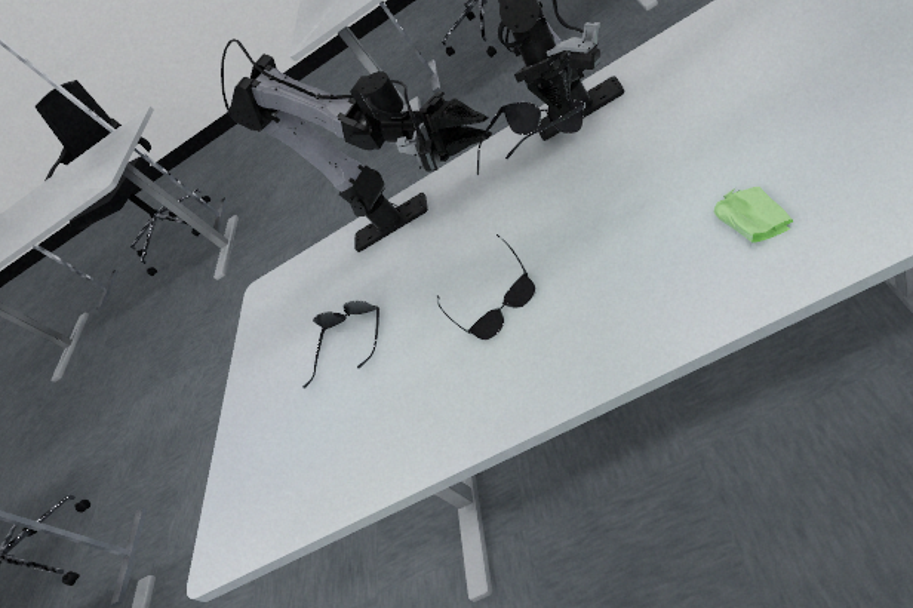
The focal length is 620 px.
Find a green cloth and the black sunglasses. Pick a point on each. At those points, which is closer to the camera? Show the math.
Green cloth: at (759, 217), depth ≈ 91.3 cm
Black sunglasses: at (350, 306), depth ≈ 124.9 cm
Compare the depths: 91.3 < 124.9
Closer to the camera: green cloth
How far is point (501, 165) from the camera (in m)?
1.35
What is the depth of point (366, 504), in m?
0.98
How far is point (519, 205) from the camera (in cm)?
123.9
